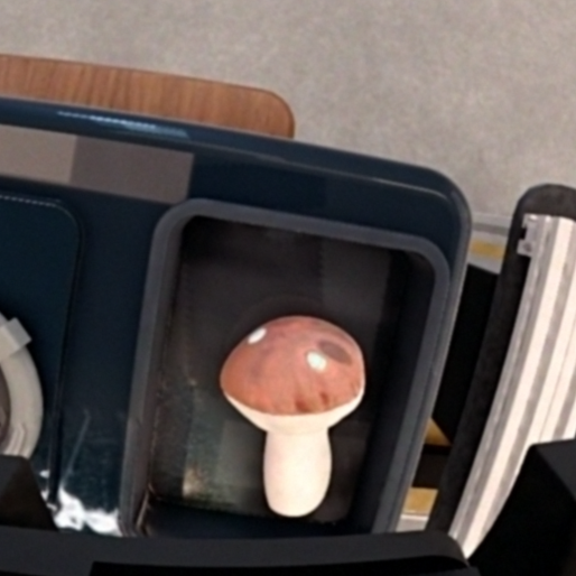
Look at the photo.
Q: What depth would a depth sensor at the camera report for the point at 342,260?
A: About 225mm.
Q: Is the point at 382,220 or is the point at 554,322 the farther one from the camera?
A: The point at 554,322.
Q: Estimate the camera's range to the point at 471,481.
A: About 273mm.
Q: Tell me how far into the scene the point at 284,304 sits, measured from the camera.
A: About 226mm.
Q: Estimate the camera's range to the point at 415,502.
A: About 834mm.
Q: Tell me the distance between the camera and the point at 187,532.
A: About 217mm.
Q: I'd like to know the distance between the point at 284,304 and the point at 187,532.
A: About 99mm.
